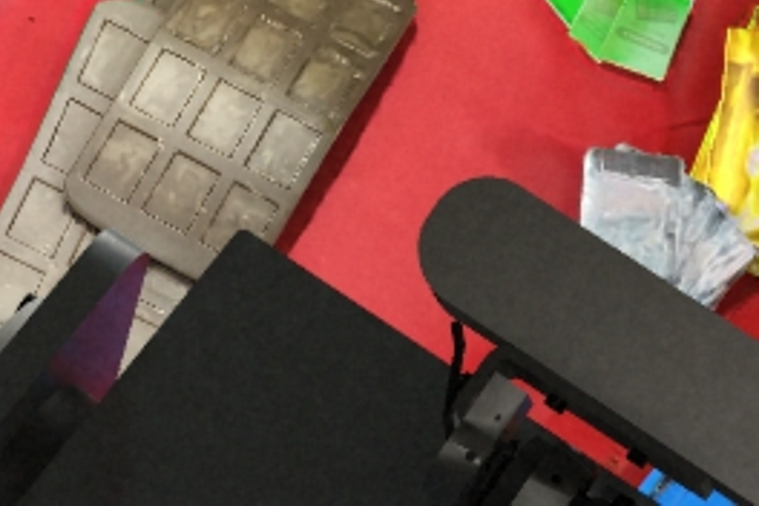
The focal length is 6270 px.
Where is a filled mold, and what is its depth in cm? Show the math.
Position in the image: (179, 119)
Edges: (152, 36), (330, 145)
Apparent size = sqrt((330 - 152)^2 + (145 - 36)^2) = 209 px
Physical size: about 10.2 cm
Distance from the camera = focal length * physical size / apparent size = 6270 * 10.2 / 209 = 306.0 cm
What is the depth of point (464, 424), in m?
1.914
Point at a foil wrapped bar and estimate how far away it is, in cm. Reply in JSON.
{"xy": [723, 257], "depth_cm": 302.7}
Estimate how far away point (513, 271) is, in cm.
191.5
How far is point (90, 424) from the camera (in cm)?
205.0
